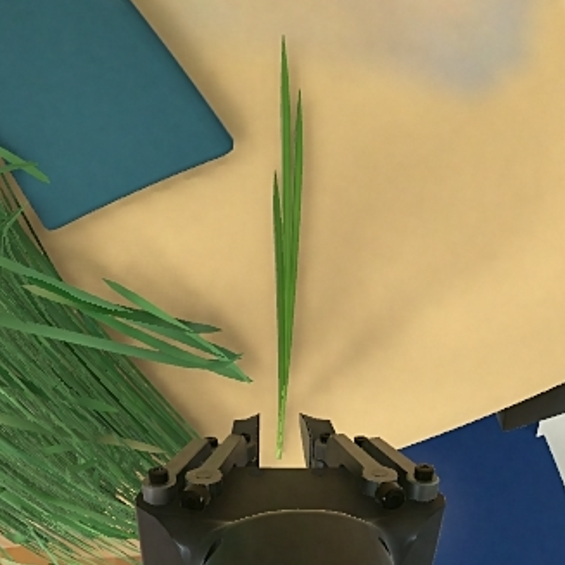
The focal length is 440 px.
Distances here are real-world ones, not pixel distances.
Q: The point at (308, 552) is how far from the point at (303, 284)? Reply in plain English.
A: The distance separating the point at (303, 284) and the point at (308, 552) is roughly 13.3 cm.
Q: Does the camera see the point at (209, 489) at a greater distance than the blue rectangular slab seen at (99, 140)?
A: Nope.
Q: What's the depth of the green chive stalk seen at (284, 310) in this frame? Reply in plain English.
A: The z-distance from the camera to the green chive stalk seen at (284, 310) is 19.8 cm.
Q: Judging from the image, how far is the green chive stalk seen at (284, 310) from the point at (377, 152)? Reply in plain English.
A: The segment joining the green chive stalk seen at (284, 310) and the point at (377, 152) has a length of 8.1 cm.
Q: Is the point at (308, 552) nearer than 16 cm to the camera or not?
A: Yep.
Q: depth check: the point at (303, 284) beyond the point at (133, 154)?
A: Yep.
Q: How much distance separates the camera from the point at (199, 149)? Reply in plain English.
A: Looking through the camera, the point at (199, 149) is about 14.5 cm away.
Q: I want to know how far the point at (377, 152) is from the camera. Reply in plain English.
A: The distance from the camera to the point at (377, 152) is 16.0 cm.
